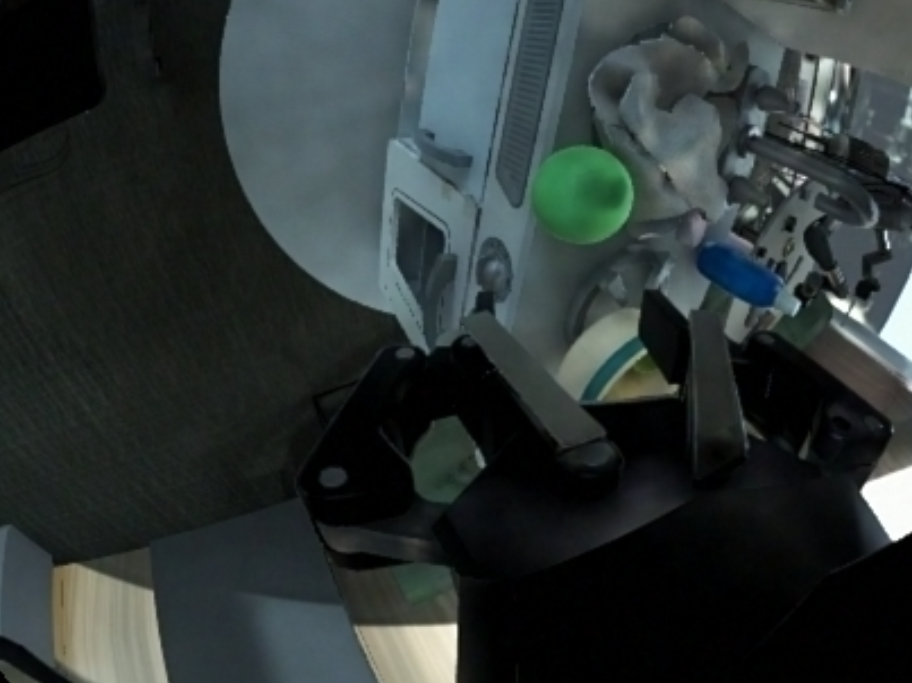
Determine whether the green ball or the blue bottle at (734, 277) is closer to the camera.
the green ball
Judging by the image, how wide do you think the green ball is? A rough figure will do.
6cm
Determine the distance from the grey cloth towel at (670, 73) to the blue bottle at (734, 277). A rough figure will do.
23cm
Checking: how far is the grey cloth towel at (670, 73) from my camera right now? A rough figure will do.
30cm
